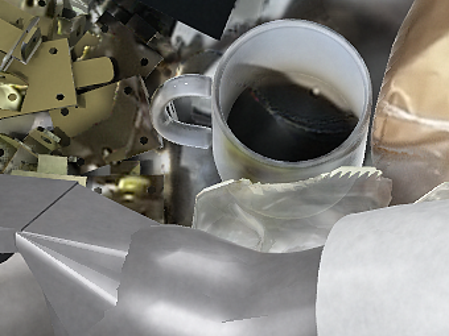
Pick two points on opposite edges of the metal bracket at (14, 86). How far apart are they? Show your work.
Real size ≈ 1.9 cm
Edge pixels: (14, 74), (14, 111)
Size in pixels = 111 - 74 = 37 px
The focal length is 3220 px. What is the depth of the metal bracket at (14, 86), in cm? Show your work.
Distance = focal length * real size / size in pixels = 3220 * 1.9 / 37 = 165.4 cm
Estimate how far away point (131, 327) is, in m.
1.241
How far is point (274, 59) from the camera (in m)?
1.674
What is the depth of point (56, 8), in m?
1.689
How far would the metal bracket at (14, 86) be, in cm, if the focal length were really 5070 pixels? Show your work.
Distance = focal length * real size / size in pixels = 5070 * 1.9 / 37 = 260.4 cm
